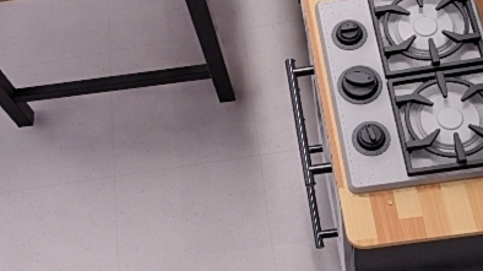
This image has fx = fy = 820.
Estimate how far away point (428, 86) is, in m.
1.07
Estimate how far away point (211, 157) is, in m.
1.69
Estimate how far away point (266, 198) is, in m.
1.62
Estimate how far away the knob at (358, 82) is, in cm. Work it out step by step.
Actual size ≈ 4.8 cm
Edge pixels: (347, 71), (372, 96)
Size in the image = √((372 − 347)² + (96 − 71)²) = 35 px
Distance = focal length × actual size / size in the image = 820 × 4.8 / 35 = 112.5 cm
